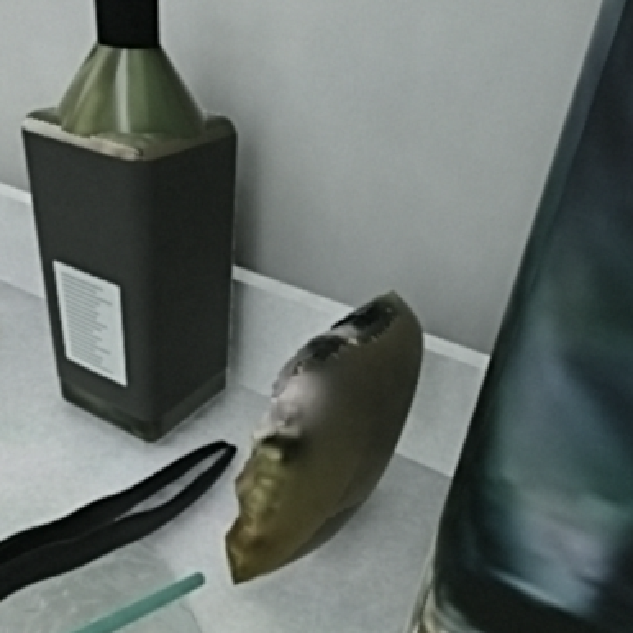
<question>Which of these is closer to the viewer: the dark bottle @ column 115, row 248 or pixel column 510, row 315?</question>
<answer>pixel column 510, row 315</answer>
<question>camera to pixel column 17, row 289 distance pls
Report lengths in cm. No need to be exact. Number only.</question>
<answer>69</answer>
<question>What's the z-distance of pixel column 195, row 555 from the camera, in cm? No need to be exact. Number only.</question>
<answer>41</answer>
<question>Give the depth of pixel column 4, row 584 relative to the camera. Report lengths in cm. No need to be exact. Number only.</question>
<answer>31</answer>
